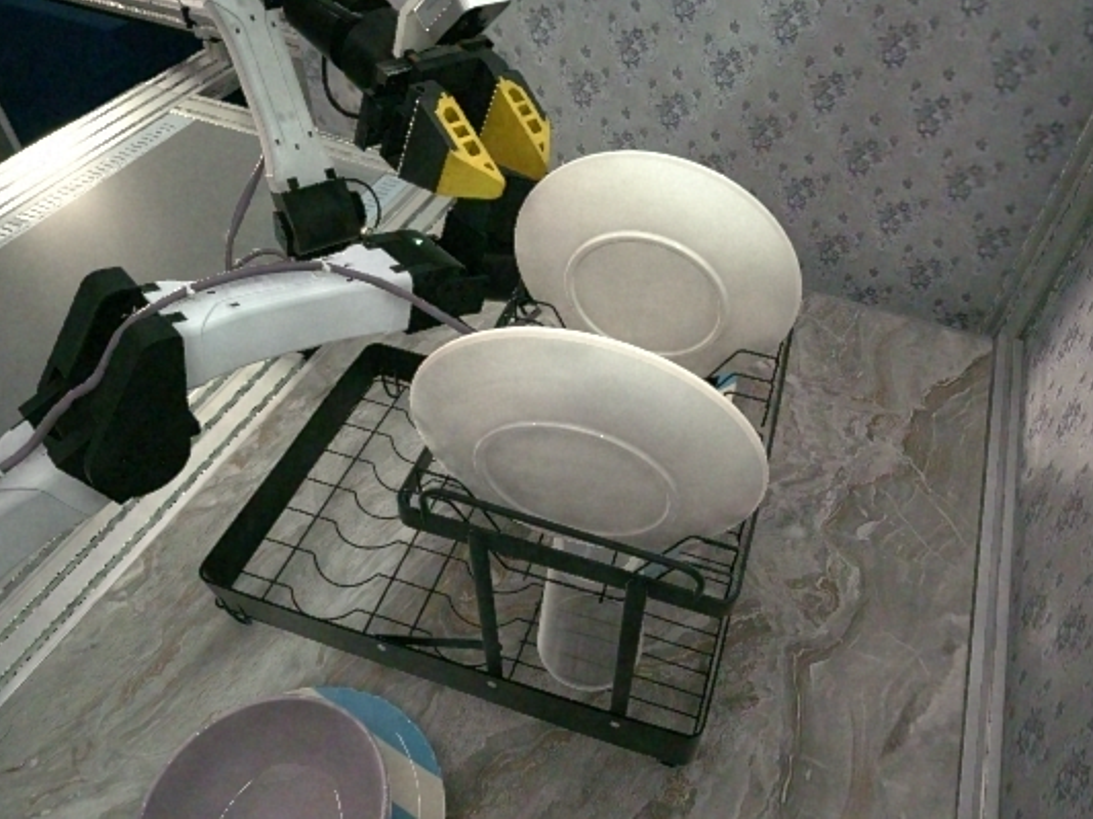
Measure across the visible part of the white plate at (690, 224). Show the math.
True size: about 19.2 cm
Edges: (523, 206), (799, 307)
Size in pixels = sqrt((799 - 523)^2 + (307 - 206)^2) = 294 px
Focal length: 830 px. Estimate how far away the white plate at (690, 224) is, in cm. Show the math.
Depth = focal length * true size / size in pixels = 830 * 19.2 / 294 = 54.2 cm
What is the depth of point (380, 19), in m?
0.531
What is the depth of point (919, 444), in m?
0.868
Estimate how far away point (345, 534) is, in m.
0.751
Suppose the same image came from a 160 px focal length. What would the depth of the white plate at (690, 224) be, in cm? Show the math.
Depth = focal length * true size / size in pixels = 160 * 19.2 / 294 = 10.4 cm
